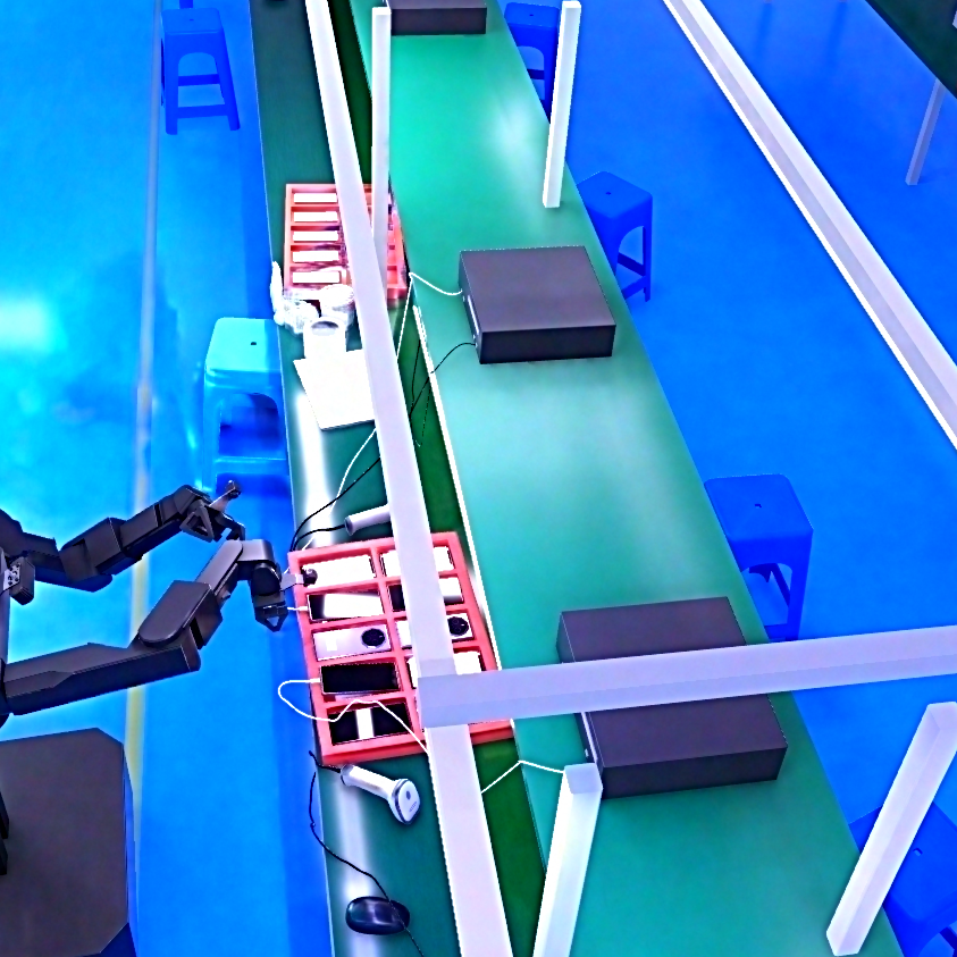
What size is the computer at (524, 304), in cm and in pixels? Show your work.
Actual span ≈ 31.8 cm
Opposite edges: (465, 308), (606, 299)
Span in the image = sqrt((606 - 465)^2 + (308 - 299)^2) = 141 px
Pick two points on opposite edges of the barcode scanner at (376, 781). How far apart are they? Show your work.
Actual span ≈ 16.4 cm
Opposite edges: (349, 764), (419, 810)
Span in the image = sqrt((419 - 349)^2 + (810 - 764)^2) = 84 px
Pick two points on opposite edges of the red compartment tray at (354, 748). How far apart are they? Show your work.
Actual span ≈ 20.5 cm
Opposite edges: (305, 660), (400, 644)
Span in the image = sqrt((400 - 305)^2 + (660 - 644)^2) = 96 px
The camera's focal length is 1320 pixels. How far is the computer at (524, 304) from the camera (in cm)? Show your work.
Distance from the camera = focal length * actual span / span in the image = 1320 * 31.8 / 141 = 297.7 cm
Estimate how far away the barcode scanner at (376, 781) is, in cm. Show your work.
Distance from the camera = focal length * actual span / span in the image = 1320 * 16.4 / 84 = 257.7 cm
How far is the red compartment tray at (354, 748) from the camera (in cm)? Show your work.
Distance from the camera = focal length * actual span / span in the image = 1320 * 20.5 / 96 = 281.9 cm
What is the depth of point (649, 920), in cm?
194.1
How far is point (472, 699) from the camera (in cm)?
137.8
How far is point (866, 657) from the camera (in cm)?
145.3
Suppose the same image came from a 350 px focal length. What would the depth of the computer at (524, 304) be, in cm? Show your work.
Distance from the camera = focal length * actual span / span in the image = 350 * 31.8 / 141 = 78.9 cm
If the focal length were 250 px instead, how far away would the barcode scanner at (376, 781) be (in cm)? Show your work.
Distance from the camera = focal length * actual span / span in the image = 250 * 16.4 / 84 = 48.8 cm
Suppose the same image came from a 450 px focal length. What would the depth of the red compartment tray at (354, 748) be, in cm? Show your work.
Distance from the camera = focal length * actual span / span in the image = 450 * 20.5 / 96 = 96.1 cm
